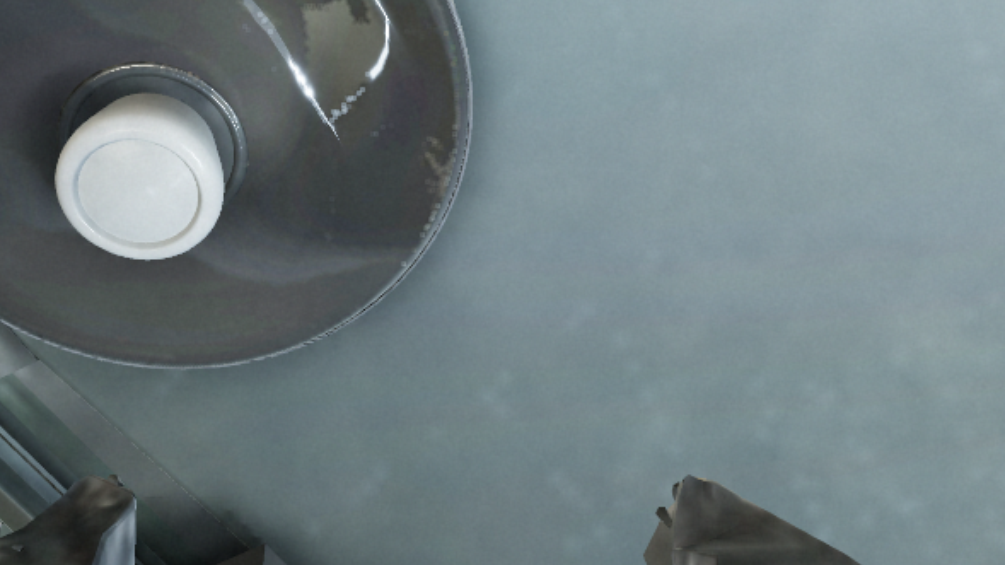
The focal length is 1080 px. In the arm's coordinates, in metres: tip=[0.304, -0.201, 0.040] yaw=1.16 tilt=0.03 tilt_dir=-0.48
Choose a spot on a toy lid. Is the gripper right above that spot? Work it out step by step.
Toy lid: at (133, 110)
Spot straight below the gripper: (382, 101)
Gap right in the picture ≈ -0.039 m
Gap up in the picture ≈ 0.005 m
Picture right, in the arm's axes = (cos(yaw), sin(yaw)) = (cos(1.16), sin(1.16)) = (0.399, 0.917)
Picture up, in the arm's axes = (-sin(yaw), cos(yaw)) = (-0.917, 0.399)
Move = gap right × picture right + gap up × picture up = -0.039 × (0.399, 0.917) + 0.005 × (-0.917, 0.399) = (-0.020, -0.034) m
New position = tip + move = (0.304, -0.201) + (-0.020, -0.034) = (0.284, -0.235) m
Distance to move = √((-0.020)² + (-0.034)²) = 0.039 m
Lined up (within 0.02 m)? 0.039 ≥ 0.02, so no
